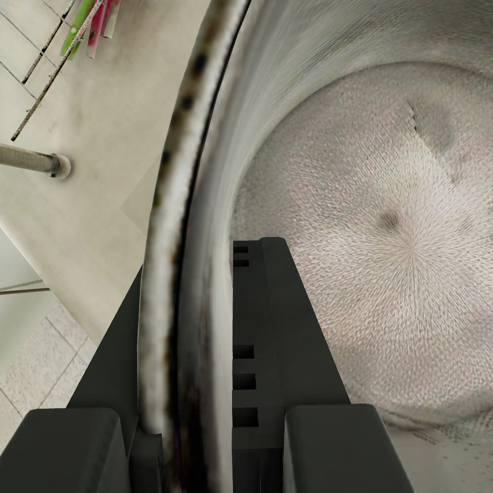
what's the in-plane offset to the utensil from the tool tip's line -> Left by 89 millimetres; up by 48 millimetres.
What's the remaining forward stroke to the utensil? -> 336 millimetres.
Find the left/right offset of the metal dish rack @ (41, 97) relative to the tips of the gripper. -> Left by 143 millimetres.
